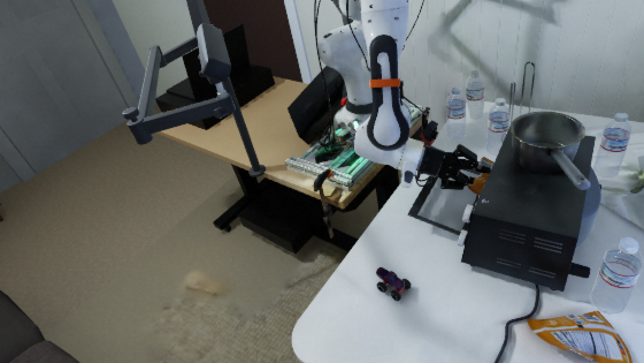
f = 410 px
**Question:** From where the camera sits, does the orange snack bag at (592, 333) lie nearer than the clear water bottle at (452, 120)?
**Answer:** Yes

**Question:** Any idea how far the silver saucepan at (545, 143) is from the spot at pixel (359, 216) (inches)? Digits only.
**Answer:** 53.2

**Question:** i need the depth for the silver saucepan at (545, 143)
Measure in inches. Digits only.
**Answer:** 39.3

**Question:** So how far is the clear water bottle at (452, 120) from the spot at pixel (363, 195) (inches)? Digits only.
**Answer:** 15.4

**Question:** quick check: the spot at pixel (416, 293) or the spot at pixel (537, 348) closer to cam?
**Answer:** spot at pixel (537, 348)

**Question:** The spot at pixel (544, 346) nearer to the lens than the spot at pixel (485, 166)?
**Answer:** Yes

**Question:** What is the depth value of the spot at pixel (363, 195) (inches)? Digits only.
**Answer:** 54.7

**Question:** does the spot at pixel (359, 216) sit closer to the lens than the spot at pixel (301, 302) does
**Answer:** No

